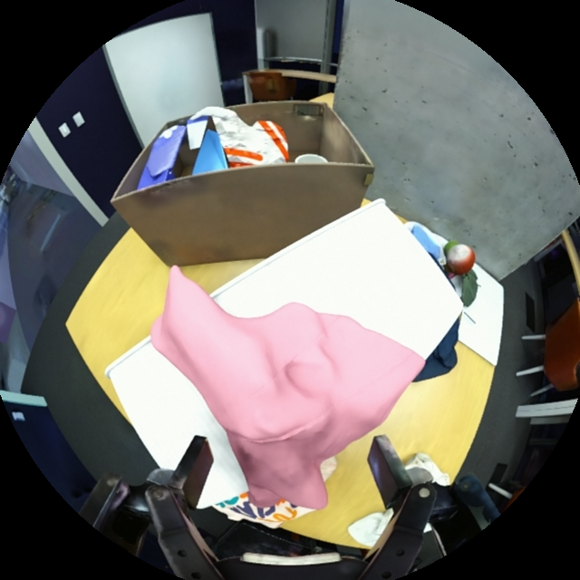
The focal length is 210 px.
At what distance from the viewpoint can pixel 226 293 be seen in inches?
6.91

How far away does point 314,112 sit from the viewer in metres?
0.457

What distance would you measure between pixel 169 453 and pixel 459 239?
0.806m

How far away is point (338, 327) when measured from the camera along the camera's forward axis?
0.519 ft

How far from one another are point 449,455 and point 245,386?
0.600 metres

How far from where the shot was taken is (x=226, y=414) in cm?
10.4

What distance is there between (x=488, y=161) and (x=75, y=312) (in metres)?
1.266

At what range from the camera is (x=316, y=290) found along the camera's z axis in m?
0.180

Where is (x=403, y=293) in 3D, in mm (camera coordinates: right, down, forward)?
(109, 3, 183)

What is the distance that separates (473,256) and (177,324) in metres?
0.619

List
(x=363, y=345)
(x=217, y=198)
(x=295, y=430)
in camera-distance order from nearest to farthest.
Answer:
(x=295, y=430) < (x=363, y=345) < (x=217, y=198)

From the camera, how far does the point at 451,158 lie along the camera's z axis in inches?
13.44

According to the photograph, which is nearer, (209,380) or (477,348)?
(209,380)

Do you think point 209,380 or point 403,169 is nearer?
point 209,380

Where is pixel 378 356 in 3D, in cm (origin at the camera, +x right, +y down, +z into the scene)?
(6.8, 5.1, 14.8)

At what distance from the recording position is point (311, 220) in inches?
15.93

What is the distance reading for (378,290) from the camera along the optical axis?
0.598ft
